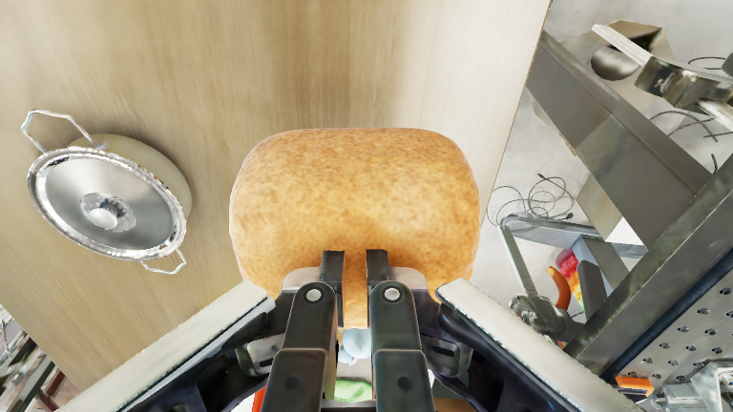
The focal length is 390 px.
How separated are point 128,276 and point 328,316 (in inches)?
12.89

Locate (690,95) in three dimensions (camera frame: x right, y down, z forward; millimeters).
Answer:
(216, -73, 260)

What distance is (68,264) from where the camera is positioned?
1.139 ft

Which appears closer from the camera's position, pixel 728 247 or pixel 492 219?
pixel 728 247

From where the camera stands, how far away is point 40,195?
25.8 cm

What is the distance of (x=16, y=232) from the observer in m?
0.323

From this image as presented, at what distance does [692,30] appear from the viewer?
2.830 feet

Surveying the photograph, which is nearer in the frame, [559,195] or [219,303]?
[219,303]

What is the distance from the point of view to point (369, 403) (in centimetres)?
8.7

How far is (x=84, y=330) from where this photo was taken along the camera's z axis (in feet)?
1.358

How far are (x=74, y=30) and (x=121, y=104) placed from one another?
0.045 meters

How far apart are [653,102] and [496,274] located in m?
0.694

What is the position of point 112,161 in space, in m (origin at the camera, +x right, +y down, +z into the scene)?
(-0.156, -0.027, 0.240)

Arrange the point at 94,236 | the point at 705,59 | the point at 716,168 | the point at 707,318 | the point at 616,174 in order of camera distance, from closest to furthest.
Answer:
1. the point at 94,236
2. the point at 707,318
3. the point at 616,174
4. the point at 705,59
5. the point at 716,168

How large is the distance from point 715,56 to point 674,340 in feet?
2.940

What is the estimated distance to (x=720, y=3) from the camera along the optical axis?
2.717ft

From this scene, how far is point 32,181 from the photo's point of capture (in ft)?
0.821
